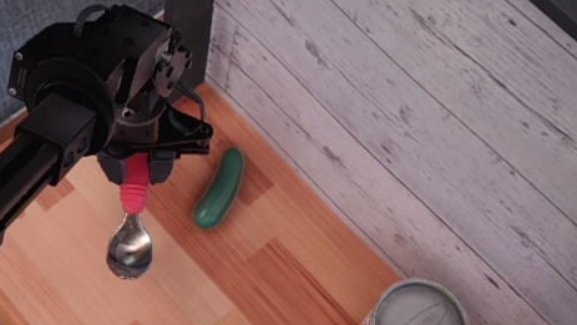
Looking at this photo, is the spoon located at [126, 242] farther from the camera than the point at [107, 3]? no
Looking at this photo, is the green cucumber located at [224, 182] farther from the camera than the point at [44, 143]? yes
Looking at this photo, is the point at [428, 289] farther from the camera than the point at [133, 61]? yes
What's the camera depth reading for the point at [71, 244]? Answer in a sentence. The point at [71, 244] is at a depth of 72.0 cm.
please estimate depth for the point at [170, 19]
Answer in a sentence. Along the camera's viewing axis, the point at [170, 19] is 66.2 cm out.
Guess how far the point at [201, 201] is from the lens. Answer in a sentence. The distance from the camera to the point at [201, 201] is 72.6 cm.
